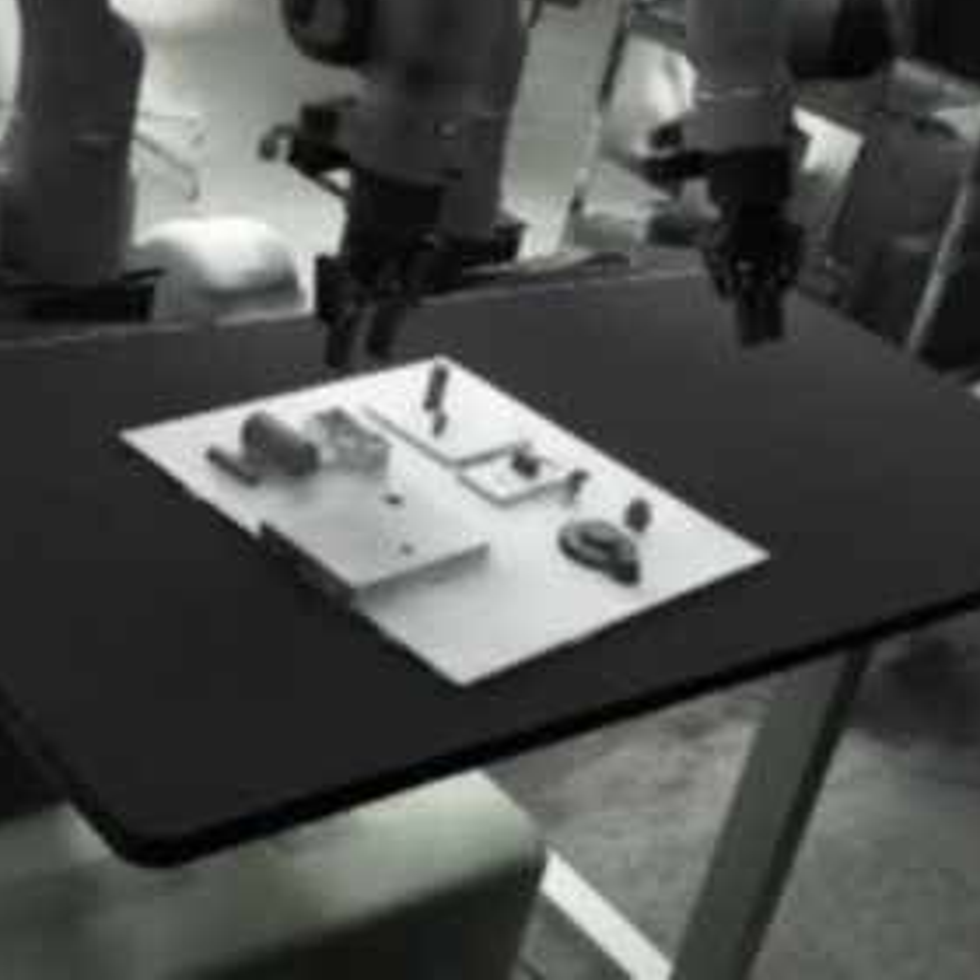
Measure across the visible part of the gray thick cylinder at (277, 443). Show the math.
Real size: about 6.7 cm
Opposite edges: (245, 422), (314, 468)
Size in pixels = sqrt((314 - 245)^2 + (468 - 422)^2) = 83 px
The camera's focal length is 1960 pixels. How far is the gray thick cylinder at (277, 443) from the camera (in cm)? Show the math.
Depth = focal length * real size / size in pixels = 1960 * 6.7 / 83 = 158.2 cm
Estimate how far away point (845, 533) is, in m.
1.71
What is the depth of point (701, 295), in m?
2.15
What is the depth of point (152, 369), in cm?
168.5
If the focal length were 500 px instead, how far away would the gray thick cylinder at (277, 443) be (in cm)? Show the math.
Depth = focal length * real size / size in pixels = 500 * 6.7 / 83 = 40.4 cm
